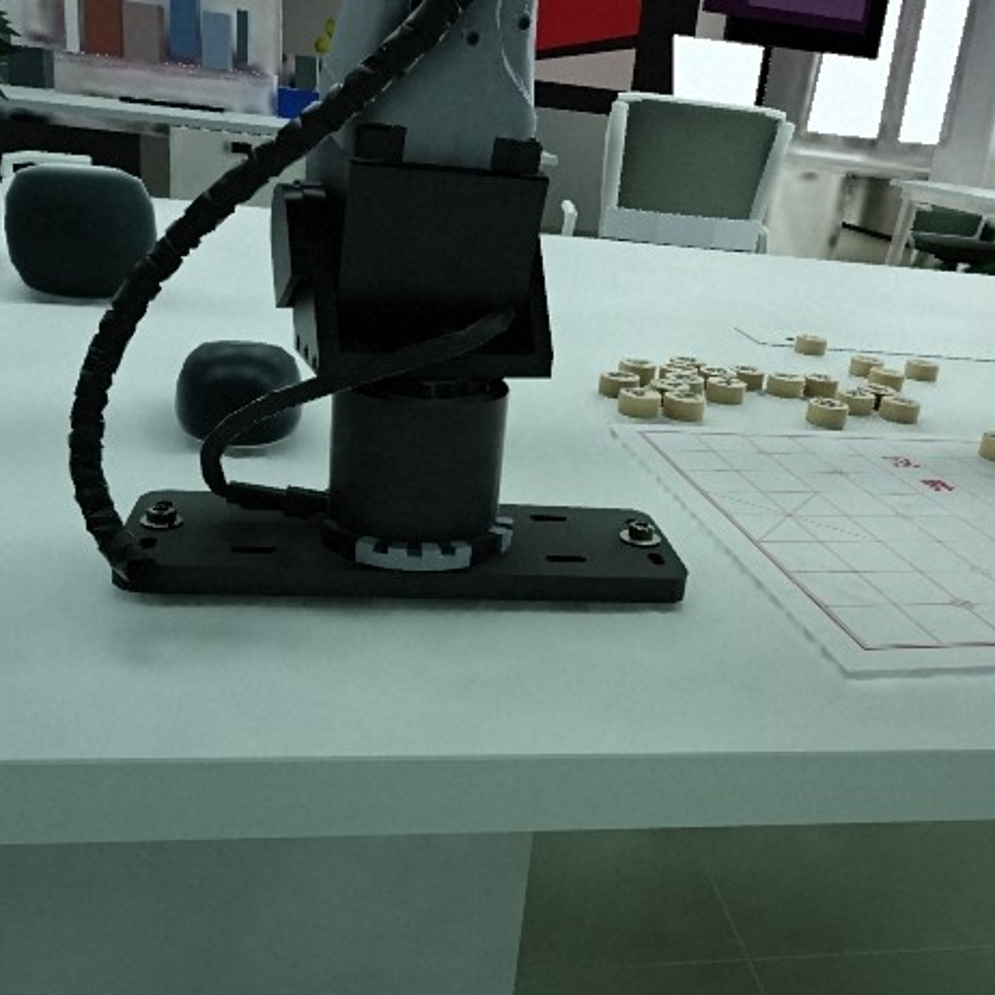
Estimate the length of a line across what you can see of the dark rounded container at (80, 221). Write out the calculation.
Actual size: about 9.7 cm
Endpoints: (80, 163), (80, 299)
Size in the image = 299 - 163 = 136 px
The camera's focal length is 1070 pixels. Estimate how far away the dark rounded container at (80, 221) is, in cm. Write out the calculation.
Distance = focal length * actual size / size in the image = 1070 * 9.7 / 136 = 76.3 cm
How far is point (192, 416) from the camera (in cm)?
48.9
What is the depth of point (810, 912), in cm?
134.3
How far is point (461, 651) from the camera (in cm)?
34.2
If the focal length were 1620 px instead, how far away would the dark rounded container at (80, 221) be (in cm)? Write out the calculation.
Distance = focal length * actual size / size in the image = 1620 * 9.7 / 136 = 115.5 cm
